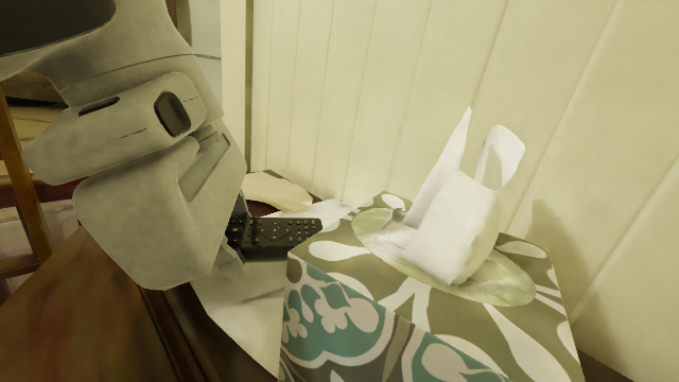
farthest of the beige paper at 266,183 and the white tissue at 448,242 ... The beige paper
distance camera to the spot at pixel 575,238 ... 25.9 cm
camera-nearest of the spot at pixel 568,38 and the spot at pixel 21,194 ... The spot at pixel 568,38
the beige paper at 266,183 to the white tissue at 448,242 dist ... 43.4 cm
est. distance the spot at pixel 575,238 to the spot at pixel 649,139 ... 10.2 cm
lens-to-spot at pixel 492,252 distance ... 14.3 cm
